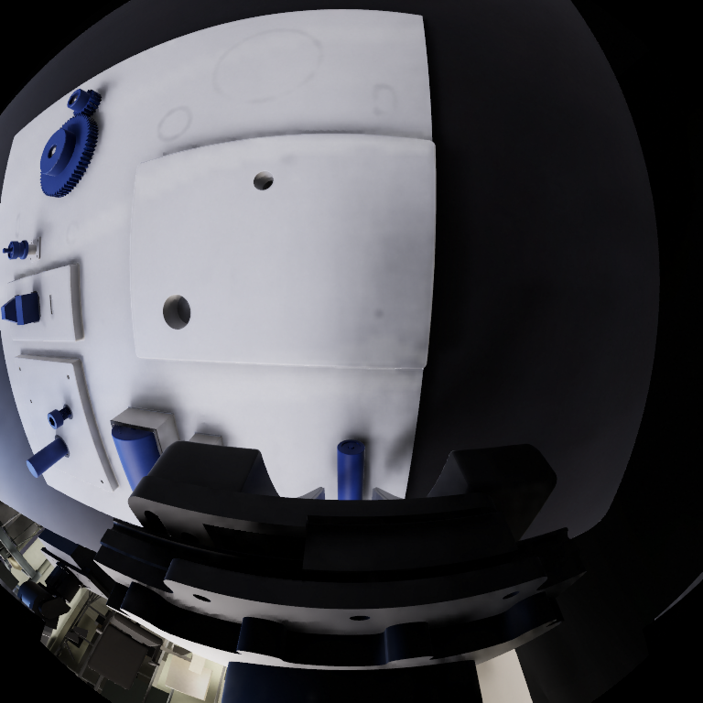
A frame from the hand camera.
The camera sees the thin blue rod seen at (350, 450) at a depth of 14 cm.
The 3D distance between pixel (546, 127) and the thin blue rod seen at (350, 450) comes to 23 cm.
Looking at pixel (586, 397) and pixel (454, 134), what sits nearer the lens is pixel (454, 134).
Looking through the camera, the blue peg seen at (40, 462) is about 12 cm away.
